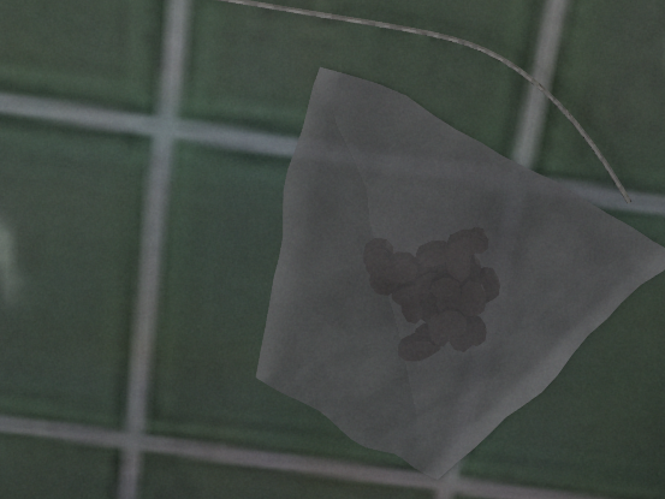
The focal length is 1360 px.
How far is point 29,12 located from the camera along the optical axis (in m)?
0.180

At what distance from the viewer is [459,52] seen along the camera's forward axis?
181 mm

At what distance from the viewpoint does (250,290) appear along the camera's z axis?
0.195 metres

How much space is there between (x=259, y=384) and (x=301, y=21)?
55mm

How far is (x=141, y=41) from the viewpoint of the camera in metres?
0.181

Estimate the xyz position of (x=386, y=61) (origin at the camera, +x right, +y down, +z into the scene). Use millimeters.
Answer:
(7, -25, 182)

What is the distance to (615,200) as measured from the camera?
0.619 ft

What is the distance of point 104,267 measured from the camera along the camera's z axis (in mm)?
194

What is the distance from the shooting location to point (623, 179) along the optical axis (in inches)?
7.38

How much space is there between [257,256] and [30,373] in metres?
0.039

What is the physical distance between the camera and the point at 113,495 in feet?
0.688

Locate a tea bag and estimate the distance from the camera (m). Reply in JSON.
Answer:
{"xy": [392, 298], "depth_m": 0.177}

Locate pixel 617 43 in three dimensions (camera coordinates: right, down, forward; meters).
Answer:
(0.038, -0.027, 0.180)

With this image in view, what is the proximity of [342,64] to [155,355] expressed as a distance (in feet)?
0.170
